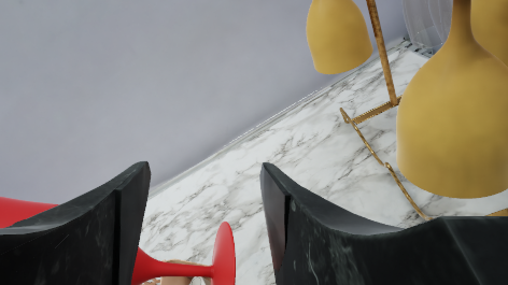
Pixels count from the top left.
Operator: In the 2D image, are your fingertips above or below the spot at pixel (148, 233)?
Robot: above
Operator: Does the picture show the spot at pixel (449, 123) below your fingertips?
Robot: no
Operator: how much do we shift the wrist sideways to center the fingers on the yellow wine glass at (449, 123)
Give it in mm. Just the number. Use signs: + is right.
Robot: +160
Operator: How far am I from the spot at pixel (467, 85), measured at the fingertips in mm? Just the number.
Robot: 175
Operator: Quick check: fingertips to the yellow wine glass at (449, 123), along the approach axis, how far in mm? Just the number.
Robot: 50
